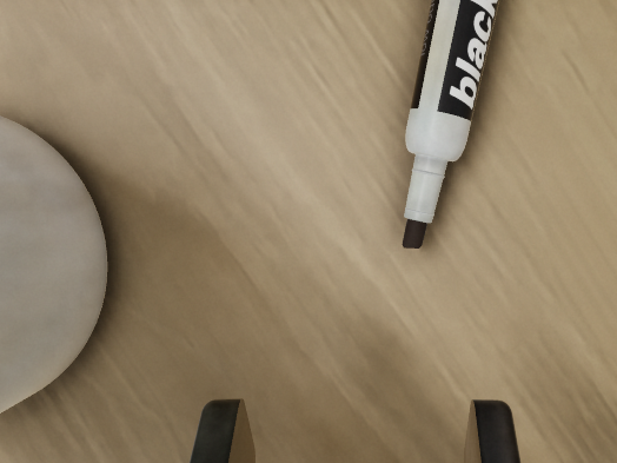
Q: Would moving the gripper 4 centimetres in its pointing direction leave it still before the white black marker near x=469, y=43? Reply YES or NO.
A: YES
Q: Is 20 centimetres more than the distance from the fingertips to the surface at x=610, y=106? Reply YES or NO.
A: YES
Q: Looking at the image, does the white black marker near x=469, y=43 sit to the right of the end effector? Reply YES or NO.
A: YES
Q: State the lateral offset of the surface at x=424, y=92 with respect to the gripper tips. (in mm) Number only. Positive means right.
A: +16
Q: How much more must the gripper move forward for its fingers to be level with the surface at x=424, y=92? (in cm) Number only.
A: 8.5
